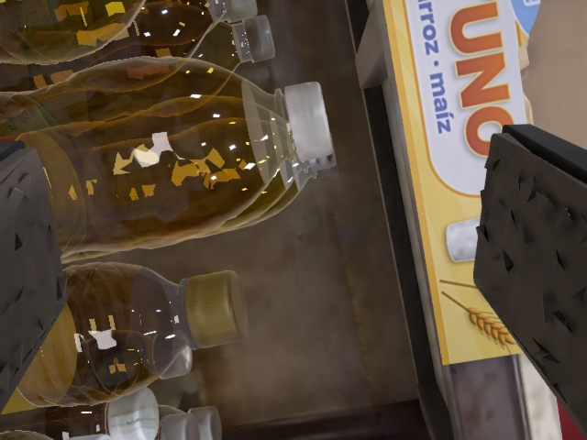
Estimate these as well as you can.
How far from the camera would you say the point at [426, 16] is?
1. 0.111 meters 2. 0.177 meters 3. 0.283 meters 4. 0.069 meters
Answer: 2. 0.177 meters
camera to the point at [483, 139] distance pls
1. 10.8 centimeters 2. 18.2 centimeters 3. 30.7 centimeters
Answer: 2. 18.2 centimeters
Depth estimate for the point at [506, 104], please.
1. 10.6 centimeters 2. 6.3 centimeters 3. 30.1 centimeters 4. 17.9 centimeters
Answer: 4. 17.9 centimeters
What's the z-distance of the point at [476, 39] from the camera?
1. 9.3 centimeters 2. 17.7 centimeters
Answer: 2. 17.7 centimeters
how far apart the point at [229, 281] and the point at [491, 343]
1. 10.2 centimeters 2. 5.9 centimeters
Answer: 1. 10.2 centimeters
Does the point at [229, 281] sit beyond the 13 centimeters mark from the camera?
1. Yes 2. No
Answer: 1. Yes
